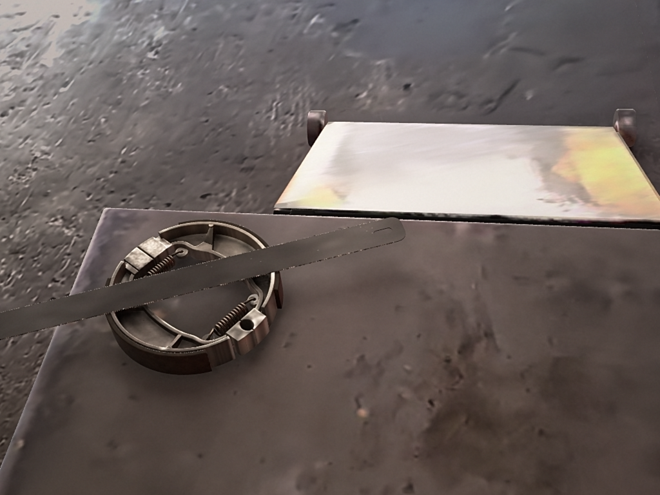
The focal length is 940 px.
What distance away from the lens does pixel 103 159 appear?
1.020 metres

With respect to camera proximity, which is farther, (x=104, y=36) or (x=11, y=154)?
(x=104, y=36)

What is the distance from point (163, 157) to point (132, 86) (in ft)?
0.457

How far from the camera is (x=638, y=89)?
103.2 cm

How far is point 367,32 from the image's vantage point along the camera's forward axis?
3.762ft

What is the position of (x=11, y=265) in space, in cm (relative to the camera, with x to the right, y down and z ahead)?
(-31.5, 1.8, 92.5)

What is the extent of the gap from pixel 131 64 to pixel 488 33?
0.433m

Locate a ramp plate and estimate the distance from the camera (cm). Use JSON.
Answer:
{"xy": [551, 189], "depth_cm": 73.6}

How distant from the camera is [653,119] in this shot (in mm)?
997

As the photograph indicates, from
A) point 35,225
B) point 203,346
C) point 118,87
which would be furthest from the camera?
point 118,87

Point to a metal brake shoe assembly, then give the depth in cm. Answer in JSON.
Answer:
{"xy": [166, 358], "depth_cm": 58.0}

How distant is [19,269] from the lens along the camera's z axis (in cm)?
92.1

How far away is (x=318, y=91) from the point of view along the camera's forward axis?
42.36 inches

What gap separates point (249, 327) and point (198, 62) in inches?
23.75

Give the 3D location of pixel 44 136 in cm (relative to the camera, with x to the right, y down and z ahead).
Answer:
(-32.1, -12.4, 105.3)

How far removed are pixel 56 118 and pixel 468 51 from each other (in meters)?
0.486

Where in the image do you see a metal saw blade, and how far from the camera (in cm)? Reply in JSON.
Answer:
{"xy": [218, 275], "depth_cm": 61.7}

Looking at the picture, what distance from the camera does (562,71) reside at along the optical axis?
3.493 feet

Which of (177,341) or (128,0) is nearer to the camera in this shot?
(177,341)

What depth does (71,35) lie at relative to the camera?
118.4cm
